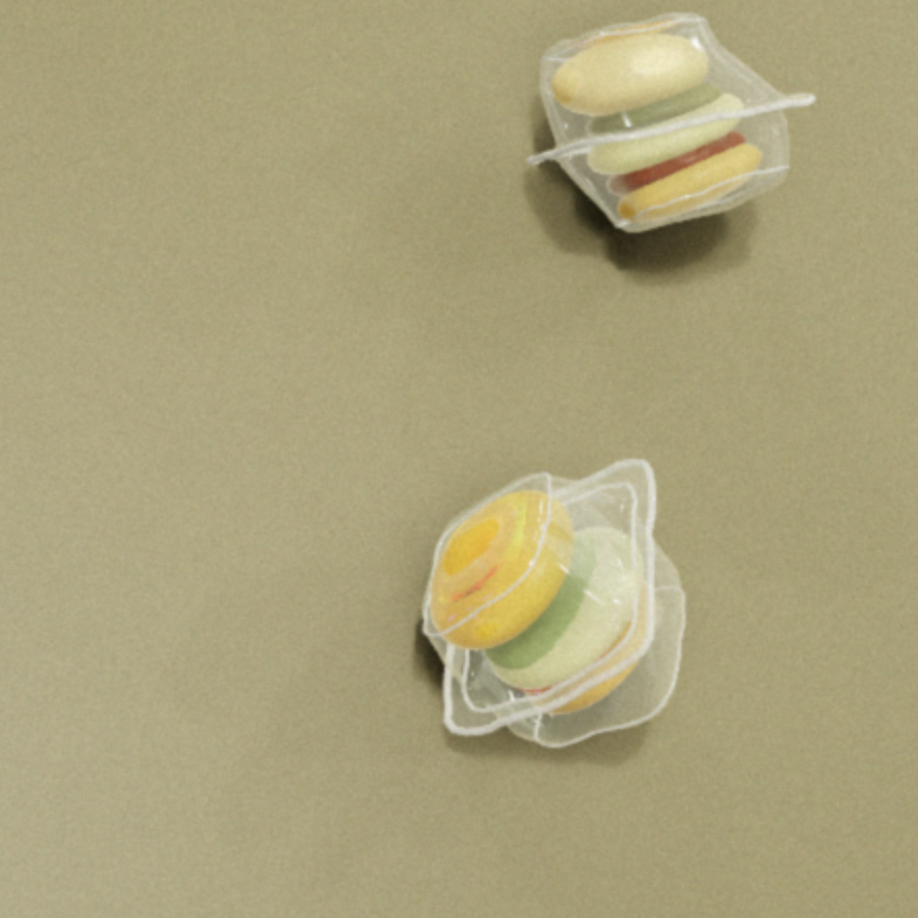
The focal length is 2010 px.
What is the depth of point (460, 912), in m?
0.289
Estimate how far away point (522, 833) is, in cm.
29.7
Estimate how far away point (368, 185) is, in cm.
33.0
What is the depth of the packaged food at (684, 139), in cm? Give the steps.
True size ≈ 4.2 cm
Edge pixels: (552, 45), (761, 194)
Size in the image = sqrt((761 - 552)^2 + (194 - 45)^2) = 257 px
Depth = focal length * true size / size in the image = 2010 * 4.2 / 257 = 32.8 cm
